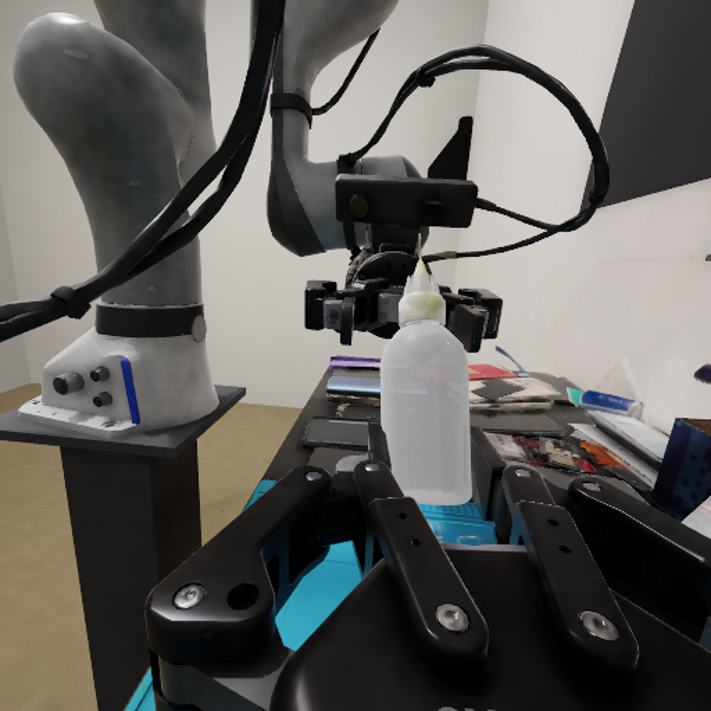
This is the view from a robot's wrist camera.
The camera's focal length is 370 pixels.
Between the blue packet located at (613,404) and the white flat pack located at (651,440), the one that comes first in depth is the white flat pack.
A string stretched from the blue packet located at (613,404) to the dark grey phone located at (332,433) would measure 42.7cm.
The distance between the camera and the translucent dropper bottle located at (438,440) comes out to 13.9cm.
Of the spot at (682,675) and the spot at (317,460), the camera is farther from the spot at (317,460).
The spot at (109,317) appears at a camera distance of 41.1cm.
